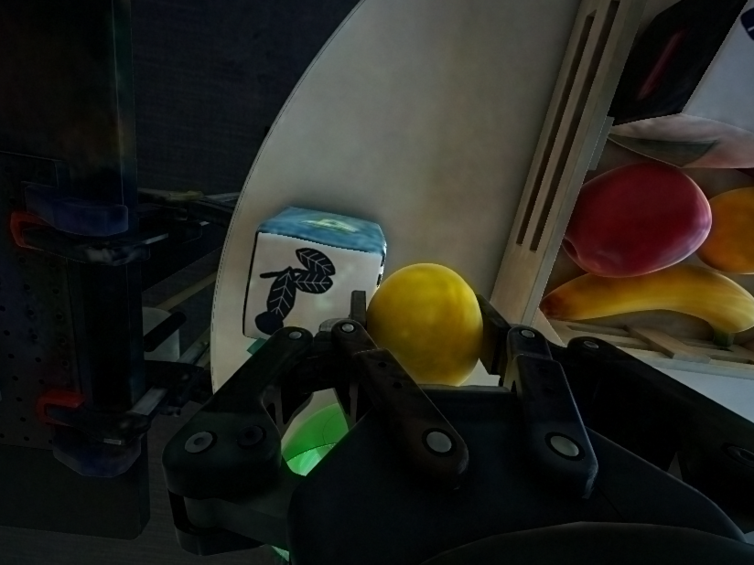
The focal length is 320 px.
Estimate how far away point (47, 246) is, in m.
0.255
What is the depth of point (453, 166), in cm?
25.3
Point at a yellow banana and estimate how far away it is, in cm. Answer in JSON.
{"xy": [562, 303], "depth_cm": 25.1}
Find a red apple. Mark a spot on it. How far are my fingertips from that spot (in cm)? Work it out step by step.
Where the fingertips would meet: pixel (414, 309), depth ≈ 16.6 cm
Red apple: pixel (646, 205), depth ≈ 19.3 cm
Ahead = object depth - fingertip depth = 19.3 - 16.6 = 2.7 cm
Right of the fingertips ≈ 14.5 cm
Down from the fingertips ≈ -5.9 cm
Total distance = √(ahead² + right² + down²) = √(2.7² + 14.5² + (-5.9)²) = 15.9 cm
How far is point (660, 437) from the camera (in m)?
0.095
